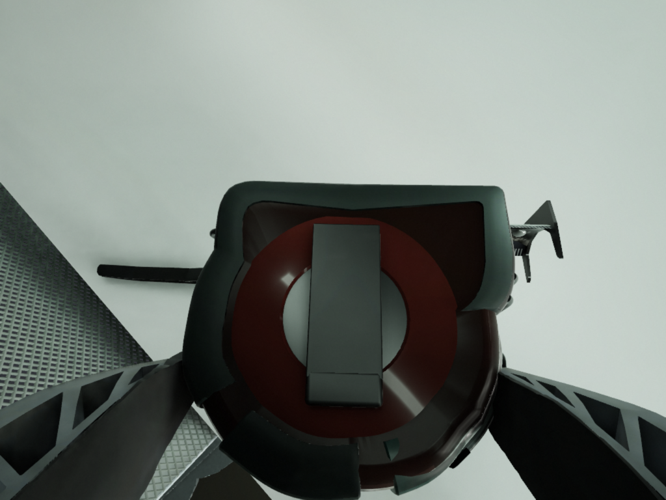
> I want to know how far the point at 602,199 is from the camera. [meters] Digits only.
0.25
> depth from camera for the tape measure seen at 351,342
[meters] Digits only.
0.10
> How far is the point at 288,9 from where the picture was taken? [meters] Digits only.
0.27
> I need to know which of the point at 352,85 and the point at 326,370 is farther from the camera.
point at 352,85
> Please tell me the depth of the point at 636,202 as seen from the camera. [meters] Digits only.
0.25
> What's the distance from my viewpoint to the point at 498,223? [meters] Digits only.
0.11
> how far is the point at 326,370 from the point at 602,199 in real life
[meters] Digits only.
0.24
